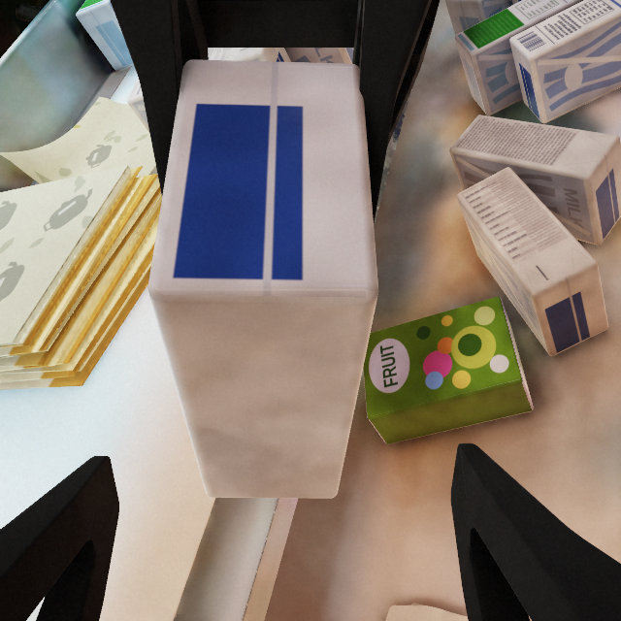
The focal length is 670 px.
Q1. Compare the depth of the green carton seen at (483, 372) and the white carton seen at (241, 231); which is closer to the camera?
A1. the white carton

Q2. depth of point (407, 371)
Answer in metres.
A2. about 0.40 m

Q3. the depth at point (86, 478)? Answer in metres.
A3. about 0.11 m

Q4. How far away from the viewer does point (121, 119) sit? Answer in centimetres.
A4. about 58 cm

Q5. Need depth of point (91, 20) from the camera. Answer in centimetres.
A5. about 63 cm

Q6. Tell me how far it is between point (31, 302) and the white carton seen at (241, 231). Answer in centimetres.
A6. about 32 cm

